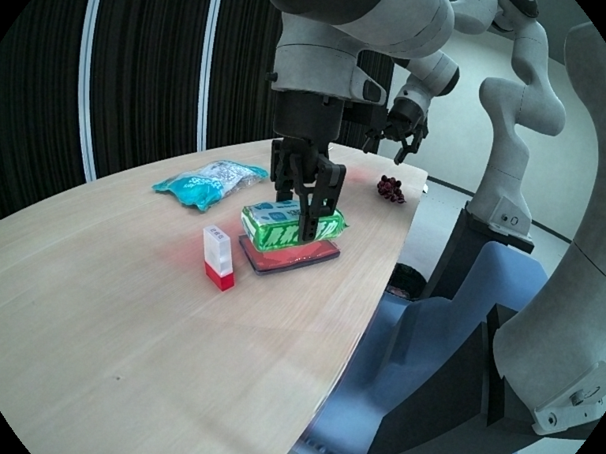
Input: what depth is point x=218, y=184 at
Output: 0.439 m.
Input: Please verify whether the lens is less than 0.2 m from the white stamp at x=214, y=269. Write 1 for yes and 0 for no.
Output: 0
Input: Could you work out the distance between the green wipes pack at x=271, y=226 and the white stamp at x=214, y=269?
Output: 0.080 m.
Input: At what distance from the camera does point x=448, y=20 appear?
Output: 0.123 m.
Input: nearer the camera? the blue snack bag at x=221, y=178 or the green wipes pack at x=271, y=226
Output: The green wipes pack.
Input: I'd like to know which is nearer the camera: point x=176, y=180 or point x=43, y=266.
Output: Point x=43, y=266.
